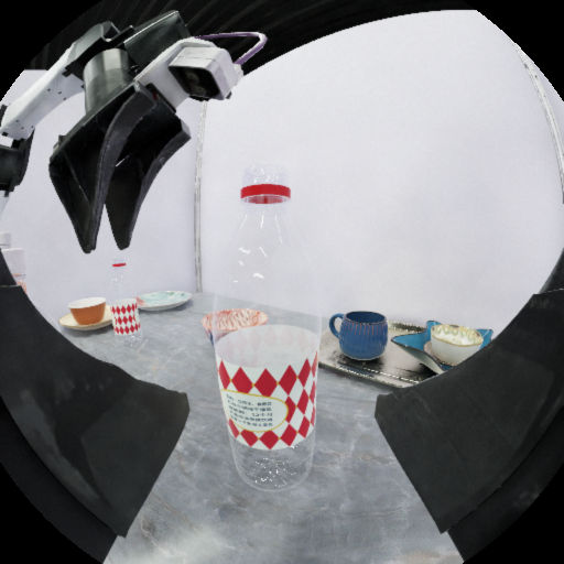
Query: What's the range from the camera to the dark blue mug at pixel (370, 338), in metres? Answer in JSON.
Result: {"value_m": 0.320}
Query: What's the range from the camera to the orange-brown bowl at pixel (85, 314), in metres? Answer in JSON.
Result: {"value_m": 0.415}
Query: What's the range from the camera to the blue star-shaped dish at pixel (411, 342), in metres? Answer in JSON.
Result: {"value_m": 0.325}
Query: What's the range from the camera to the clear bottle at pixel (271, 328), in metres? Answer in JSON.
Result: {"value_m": 0.102}
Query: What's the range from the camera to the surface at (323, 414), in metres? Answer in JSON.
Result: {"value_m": 0.224}
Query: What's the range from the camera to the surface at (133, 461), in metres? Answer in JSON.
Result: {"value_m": 0.042}
